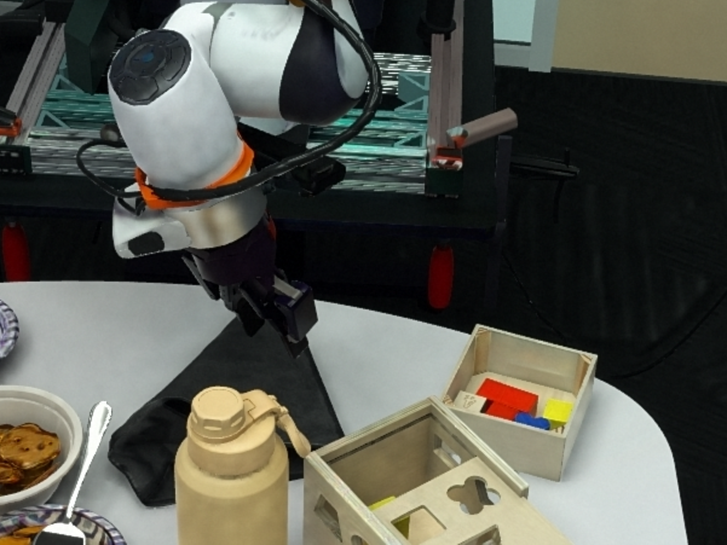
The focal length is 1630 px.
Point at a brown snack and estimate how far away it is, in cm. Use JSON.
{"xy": [27, 459], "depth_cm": 150.6}
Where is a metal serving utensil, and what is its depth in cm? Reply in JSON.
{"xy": [96, 424], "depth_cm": 149.9}
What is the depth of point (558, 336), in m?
2.931
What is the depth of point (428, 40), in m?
2.035
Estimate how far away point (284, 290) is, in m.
1.427
